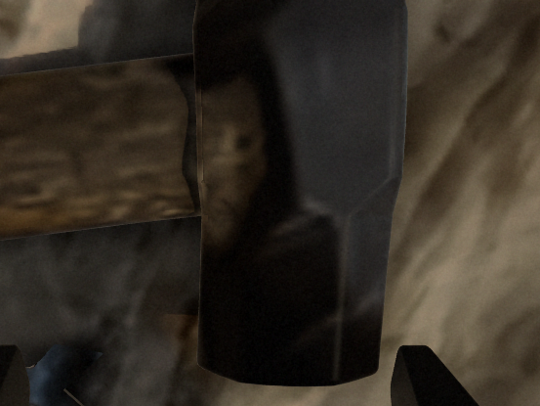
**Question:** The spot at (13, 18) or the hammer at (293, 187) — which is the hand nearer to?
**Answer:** hammer at (293, 187)

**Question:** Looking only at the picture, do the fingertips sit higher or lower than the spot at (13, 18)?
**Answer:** lower

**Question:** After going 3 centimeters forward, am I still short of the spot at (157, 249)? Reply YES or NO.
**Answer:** YES

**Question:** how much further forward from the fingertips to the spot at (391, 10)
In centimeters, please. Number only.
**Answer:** 5.4

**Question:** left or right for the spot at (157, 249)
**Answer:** left

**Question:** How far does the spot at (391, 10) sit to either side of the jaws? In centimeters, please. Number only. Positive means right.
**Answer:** 3.1

